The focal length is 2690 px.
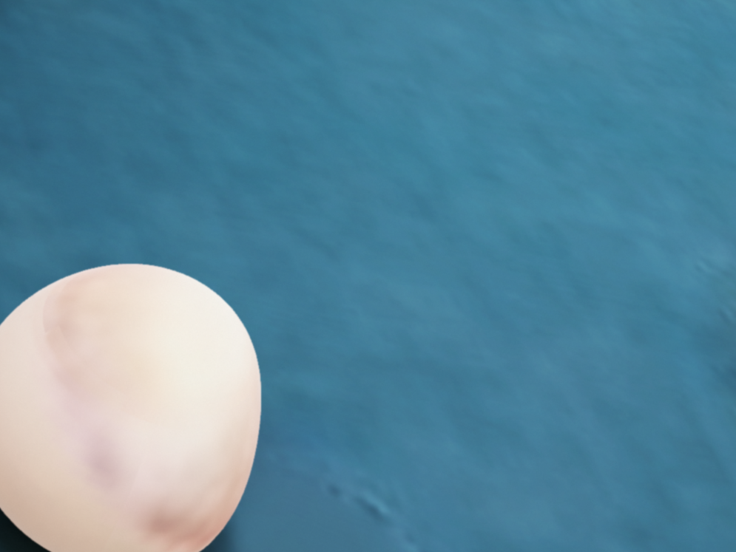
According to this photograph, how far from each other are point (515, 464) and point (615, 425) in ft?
0.133

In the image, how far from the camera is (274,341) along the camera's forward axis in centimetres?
63.7

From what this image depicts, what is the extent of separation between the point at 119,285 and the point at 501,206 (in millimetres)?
215

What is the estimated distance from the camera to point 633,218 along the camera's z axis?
750 millimetres

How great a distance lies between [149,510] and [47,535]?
22 mm

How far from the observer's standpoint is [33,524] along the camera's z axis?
1.723 ft

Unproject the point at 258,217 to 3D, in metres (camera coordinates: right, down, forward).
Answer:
(-0.027, -0.015, 0.674)

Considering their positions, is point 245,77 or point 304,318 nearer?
point 304,318

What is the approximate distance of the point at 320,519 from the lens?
59.4 centimetres

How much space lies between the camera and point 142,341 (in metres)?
0.518

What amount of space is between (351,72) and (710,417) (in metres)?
0.143

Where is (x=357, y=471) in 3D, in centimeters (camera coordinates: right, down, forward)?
(-0.2, 4.4, 61.3)

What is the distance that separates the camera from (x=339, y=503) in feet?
1.973

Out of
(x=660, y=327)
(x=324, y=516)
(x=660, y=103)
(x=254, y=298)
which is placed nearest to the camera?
(x=324, y=516)

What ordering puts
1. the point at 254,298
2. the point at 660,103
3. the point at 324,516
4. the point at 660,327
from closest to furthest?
1. the point at 324,516
2. the point at 254,298
3. the point at 660,327
4. the point at 660,103

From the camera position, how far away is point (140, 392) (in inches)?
20.24

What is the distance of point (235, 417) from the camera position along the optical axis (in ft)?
1.730

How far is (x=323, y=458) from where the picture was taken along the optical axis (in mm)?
611

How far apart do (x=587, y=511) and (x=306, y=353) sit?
0.076m

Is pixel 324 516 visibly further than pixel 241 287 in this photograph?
No

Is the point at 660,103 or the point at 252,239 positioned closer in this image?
the point at 252,239

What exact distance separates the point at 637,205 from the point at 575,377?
0.308ft

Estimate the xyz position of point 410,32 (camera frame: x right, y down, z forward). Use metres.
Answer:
(0.012, -0.071, 0.777)
